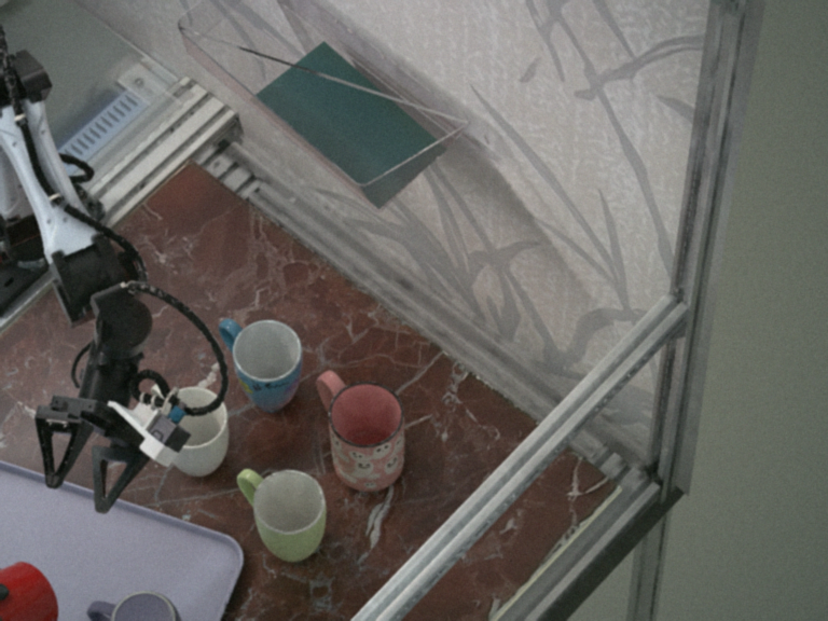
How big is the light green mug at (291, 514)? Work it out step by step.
Actual size ≈ 10.7 cm
Opposite edges: (274, 473), (309, 555)
Size in the image = sqrt((309 - 274)^2 + (555 - 473)^2) = 89 px
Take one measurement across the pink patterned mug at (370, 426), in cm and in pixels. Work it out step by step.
Actual size ≈ 8.9 cm
Opposite edges: (330, 435), (404, 419)
Size in the image = sqrt((404 - 330)^2 + (435 - 419)^2) = 76 px
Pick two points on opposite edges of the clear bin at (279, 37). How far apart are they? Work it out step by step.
Actual size ≈ 14.4 cm
Opposite edges: (276, 128), (357, 32)
Size in the image = sqrt((357 - 276)^2 + (128 - 32)^2) = 126 px
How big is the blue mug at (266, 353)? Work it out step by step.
Actual size ≈ 10.7 cm
Opposite edges: (254, 323), (286, 404)
Size in the image = sqrt((286 - 254)^2 + (404 - 323)^2) = 87 px
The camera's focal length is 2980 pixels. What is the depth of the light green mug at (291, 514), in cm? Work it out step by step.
Depth = focal length * actual size / size in the image = 2980 * 10.7 / 89 = 358.3 cm
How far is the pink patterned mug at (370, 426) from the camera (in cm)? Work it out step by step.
Depth = focal length * actual size / size in the image = 2980 * 8.9 / 76 = 349.0 cm
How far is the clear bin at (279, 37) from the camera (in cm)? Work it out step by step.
Depth = focal length * actual size / size in the image = 2980 * 14.4 / 126 = 340.6 cm
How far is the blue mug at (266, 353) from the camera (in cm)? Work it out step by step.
Depth = focal length * actual size / size in the image = 2980 * 10.7 / 87 = 366.5 cm
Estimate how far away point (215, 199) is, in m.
3.741
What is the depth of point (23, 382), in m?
3.613
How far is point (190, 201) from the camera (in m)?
3.741
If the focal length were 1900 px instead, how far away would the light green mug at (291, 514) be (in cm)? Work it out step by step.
Depth = focal length * actual size / size in the image = 1900 * 10.7 / 89 = 228.4 cm
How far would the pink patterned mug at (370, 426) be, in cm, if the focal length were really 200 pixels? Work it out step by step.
Depth = focal length * actual size / size in the image = 200 * 8.9 / 76 = 23.4 cm
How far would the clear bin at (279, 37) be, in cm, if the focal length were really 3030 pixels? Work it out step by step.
Depth = focal length * actual size / size in the image = 3030 * 14.4 / 126 = 346.3 cm
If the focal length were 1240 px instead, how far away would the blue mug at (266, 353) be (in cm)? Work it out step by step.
Depth = focal length * actual size / size in the image = 1240 * 10.7 / 87 = 152.5 cm
